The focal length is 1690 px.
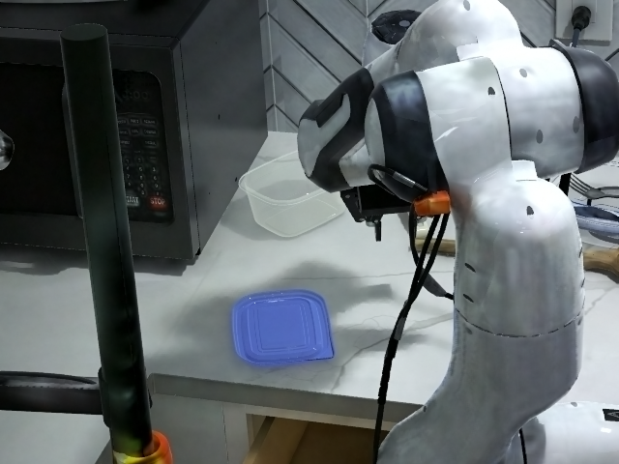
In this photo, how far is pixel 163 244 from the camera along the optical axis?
7.162ft

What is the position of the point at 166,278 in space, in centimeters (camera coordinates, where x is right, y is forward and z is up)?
(-18.6, 220.4, -6.1)

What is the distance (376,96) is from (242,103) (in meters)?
0.972

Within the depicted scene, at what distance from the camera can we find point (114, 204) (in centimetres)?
117.7

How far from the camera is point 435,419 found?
1473 mm

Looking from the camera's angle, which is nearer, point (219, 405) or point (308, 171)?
point (308, 171)

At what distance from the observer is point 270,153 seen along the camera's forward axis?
249.3 cm

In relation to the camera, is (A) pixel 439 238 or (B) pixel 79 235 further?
(B) pixel 79 235

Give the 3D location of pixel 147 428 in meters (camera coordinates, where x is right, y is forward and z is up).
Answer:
(-0.122, 1.271, -0.148)

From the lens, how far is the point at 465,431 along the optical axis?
1447 mm

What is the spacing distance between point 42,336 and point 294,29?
63.6 centimetres

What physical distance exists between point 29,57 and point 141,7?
160 millimetres

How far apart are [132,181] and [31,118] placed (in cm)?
15.0

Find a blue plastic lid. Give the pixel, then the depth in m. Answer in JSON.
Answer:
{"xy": [287, 340], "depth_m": 2.048}

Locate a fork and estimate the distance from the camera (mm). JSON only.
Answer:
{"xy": [593, 195], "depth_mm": 2264}

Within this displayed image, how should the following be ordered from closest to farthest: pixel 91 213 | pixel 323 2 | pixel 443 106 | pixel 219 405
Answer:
pixel 91 213, pixel 443 106, pixel 219 405, pixel 323 2

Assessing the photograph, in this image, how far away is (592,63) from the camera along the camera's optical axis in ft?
4.562

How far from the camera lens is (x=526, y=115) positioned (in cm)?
136.6

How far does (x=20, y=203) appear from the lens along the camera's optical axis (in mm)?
2211
